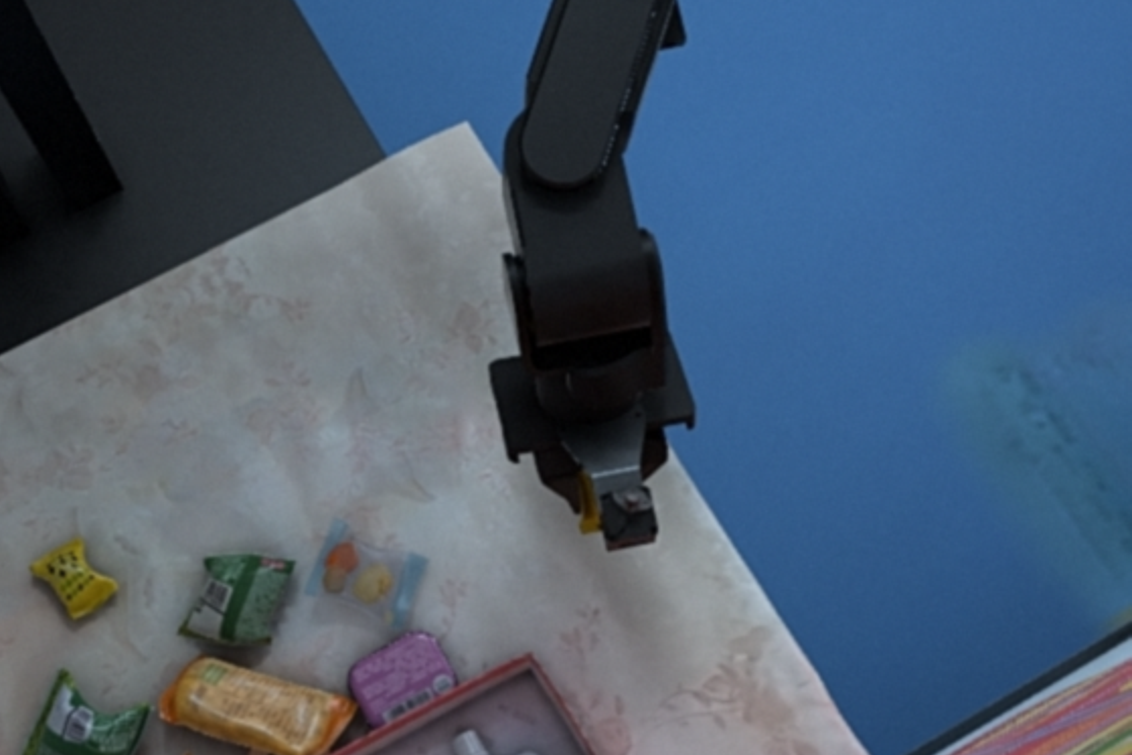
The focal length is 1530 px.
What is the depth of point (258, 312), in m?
1.014
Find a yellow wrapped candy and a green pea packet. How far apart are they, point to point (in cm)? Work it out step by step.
Yellow wrapped candy: at (71, 565), depth ≈ 94.2 cm
Green pea packet: at (77, 723), depth ≈ 88.7 cm
Offset in the image plane ≈ 8.8 cm
Depth offset = 94.2 - 88.7 = 5.5 cm
Straight-line distance = sqrt(offset in the image plane^2 + depth offset^2) = sqrt(8.8^2 + 5.5^2) = 10.4 cm
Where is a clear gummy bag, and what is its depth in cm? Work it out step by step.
Location: (393, 592)
Opposite edges: (318, 554), (414, 592)
Span in pixels = sqrt((414 - 318)^2 + (592 - 554)^2) = 103 px
Physical span ≈ 6.4 cm
Depth = focal length * physical span / span in pixels = 1530 * 6.4 / 103 = 95.1 cm
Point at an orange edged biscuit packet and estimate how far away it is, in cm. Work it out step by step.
Location: (266, 707)
Opposite edges: (172, 682), (336, 737)
Span in pixels = sqrt((336 - 172)^2 + (737 - 682)^2) = 173 px
Physical span ≈ 10.3 cm
Depth = focal length * physical span / span in pixels = 1530 * 10.3 / 173 = 91.1 cm
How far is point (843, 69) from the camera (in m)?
1.730
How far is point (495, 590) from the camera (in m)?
0.949
